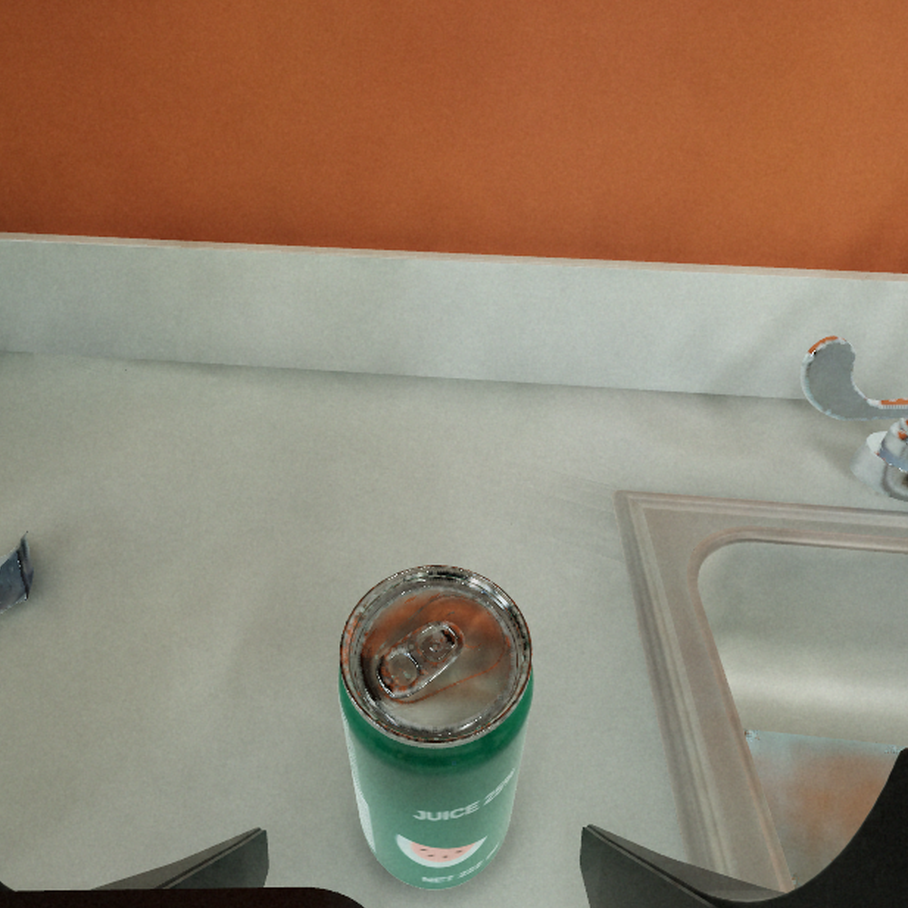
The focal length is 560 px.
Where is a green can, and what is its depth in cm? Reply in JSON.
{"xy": [440, 717], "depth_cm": 14.4}
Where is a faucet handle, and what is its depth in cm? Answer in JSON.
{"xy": [835, 390], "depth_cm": 32.0}
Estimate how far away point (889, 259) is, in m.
0.402
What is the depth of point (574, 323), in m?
0.434
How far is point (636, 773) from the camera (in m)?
0.226
